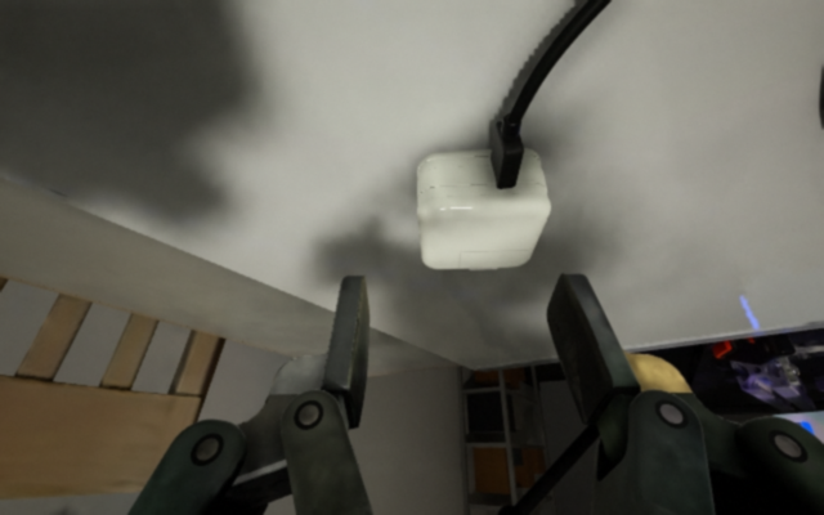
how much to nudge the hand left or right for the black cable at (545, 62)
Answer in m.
0.016 m right.
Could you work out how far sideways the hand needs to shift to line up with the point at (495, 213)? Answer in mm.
11 mm right.
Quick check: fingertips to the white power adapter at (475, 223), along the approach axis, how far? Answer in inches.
Around 0.6 in.
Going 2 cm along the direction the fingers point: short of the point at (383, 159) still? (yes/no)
Yes.
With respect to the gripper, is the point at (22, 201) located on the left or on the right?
Left.
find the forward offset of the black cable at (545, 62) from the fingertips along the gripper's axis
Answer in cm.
Around 1.3 cm.
